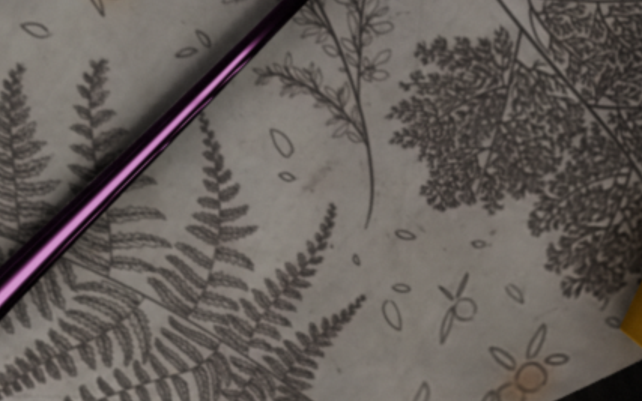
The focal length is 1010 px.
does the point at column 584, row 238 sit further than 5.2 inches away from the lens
Yes.

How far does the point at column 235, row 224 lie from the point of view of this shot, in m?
0.265

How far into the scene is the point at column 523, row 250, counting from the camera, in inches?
11.3

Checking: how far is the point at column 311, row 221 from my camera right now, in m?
0.270

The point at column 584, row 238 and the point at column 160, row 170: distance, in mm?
121

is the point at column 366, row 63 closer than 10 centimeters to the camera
No.

